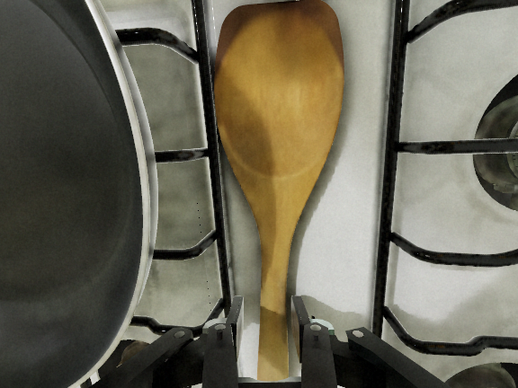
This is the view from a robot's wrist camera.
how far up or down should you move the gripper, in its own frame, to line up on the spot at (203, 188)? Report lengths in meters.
Up by 0.086 m

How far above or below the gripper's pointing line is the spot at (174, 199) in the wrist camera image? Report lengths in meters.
Up by 0.077 m

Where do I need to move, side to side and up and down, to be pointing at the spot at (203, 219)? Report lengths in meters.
Left by 0.053 m, up by 0.061 m

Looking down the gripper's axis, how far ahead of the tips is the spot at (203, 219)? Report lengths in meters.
Around 0.025 m

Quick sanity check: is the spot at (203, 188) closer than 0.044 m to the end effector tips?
No

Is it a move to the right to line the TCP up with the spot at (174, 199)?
No

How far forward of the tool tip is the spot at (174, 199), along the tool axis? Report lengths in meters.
Around 0.023 m

